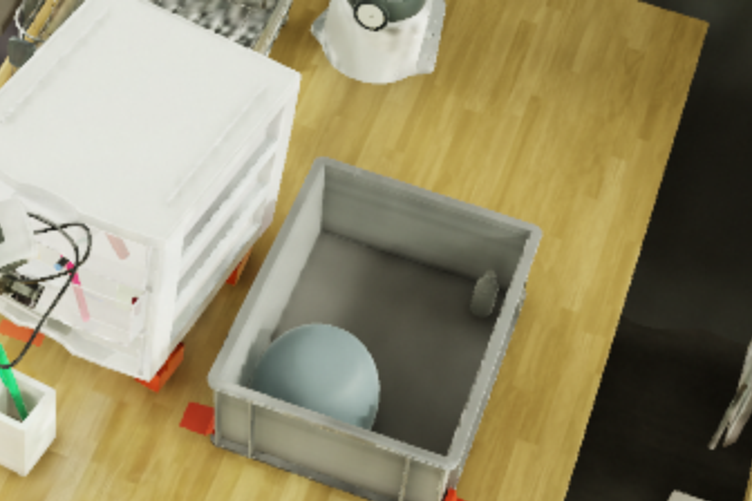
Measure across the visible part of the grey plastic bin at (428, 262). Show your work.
True size ≈ 30.6 cm
Edges: (248, 291), (496, 378)
Size in pixels = √((496 - 248)² + (378 - 291)²) = 263 px
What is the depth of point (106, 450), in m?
2.005
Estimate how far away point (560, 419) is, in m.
2.075
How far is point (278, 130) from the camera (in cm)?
197.8
